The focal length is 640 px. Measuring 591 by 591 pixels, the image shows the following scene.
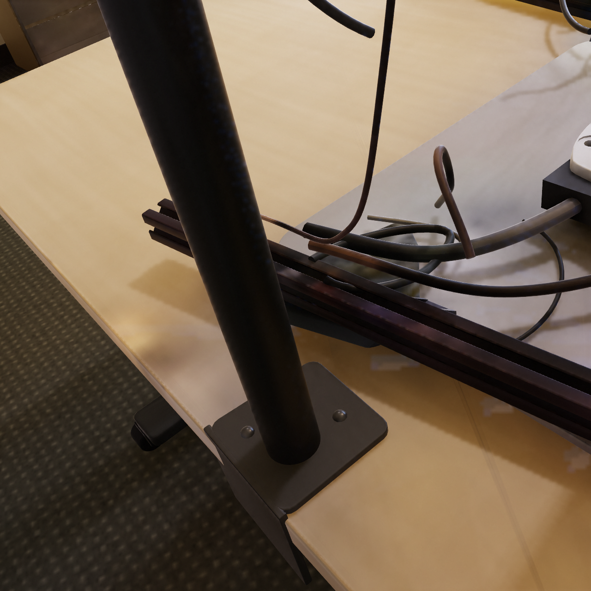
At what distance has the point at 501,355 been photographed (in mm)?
354

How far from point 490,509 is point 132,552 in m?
1.004

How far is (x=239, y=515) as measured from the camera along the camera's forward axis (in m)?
1.184

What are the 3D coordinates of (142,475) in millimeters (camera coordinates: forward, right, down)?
(1296, -309, 364)

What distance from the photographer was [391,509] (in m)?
0.333

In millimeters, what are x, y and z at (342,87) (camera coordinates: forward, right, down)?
(722, 53, -235)

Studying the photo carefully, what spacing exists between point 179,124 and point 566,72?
523 millimetres

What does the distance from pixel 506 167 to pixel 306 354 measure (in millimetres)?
236

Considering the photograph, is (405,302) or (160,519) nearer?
(405,302)

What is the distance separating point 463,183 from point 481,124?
0.095 meters

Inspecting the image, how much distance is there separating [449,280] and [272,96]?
1.439ft

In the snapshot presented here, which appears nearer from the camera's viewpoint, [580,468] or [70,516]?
[580,468]

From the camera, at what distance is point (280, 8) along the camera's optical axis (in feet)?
3.172

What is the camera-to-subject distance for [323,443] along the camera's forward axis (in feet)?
1.197

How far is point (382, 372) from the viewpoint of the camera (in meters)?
0.402

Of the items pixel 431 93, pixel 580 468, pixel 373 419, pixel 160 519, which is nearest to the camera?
pixel 580 468

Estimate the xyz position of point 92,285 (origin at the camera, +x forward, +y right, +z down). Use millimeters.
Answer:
(531, -168, -9)

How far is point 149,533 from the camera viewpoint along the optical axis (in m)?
1.193

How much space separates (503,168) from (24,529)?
1.162 metres

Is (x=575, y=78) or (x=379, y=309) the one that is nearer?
(x=379, y=309)

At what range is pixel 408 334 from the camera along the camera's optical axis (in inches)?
14.56

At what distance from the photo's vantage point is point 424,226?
44.8 cm

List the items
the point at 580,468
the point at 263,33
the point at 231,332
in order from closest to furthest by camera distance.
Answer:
the point at 231,332 < the point at 580,468 < the point at 263,33
